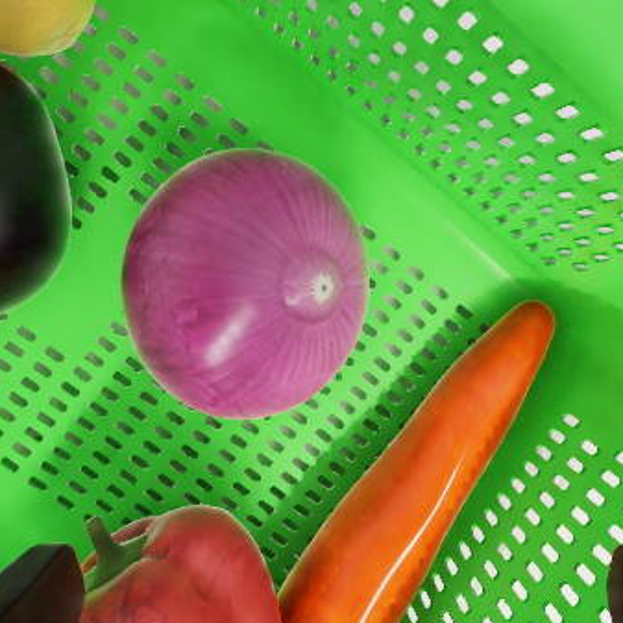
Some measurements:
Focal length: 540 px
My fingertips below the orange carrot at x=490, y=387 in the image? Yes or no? yes
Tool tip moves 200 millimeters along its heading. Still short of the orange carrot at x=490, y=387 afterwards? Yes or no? no
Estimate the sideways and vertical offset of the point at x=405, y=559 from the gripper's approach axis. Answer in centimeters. right by 2.2 centimeters and down by 6.7 centimeters
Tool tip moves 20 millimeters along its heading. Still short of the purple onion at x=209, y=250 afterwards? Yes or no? yes
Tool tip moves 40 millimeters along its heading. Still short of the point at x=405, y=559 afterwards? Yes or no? yes
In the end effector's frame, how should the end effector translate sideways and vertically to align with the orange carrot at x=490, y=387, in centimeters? right by 5.0 centimeters and down by 2.4 centimeters
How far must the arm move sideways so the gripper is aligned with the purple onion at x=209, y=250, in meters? left by 0.030 meters
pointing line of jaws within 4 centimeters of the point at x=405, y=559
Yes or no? no
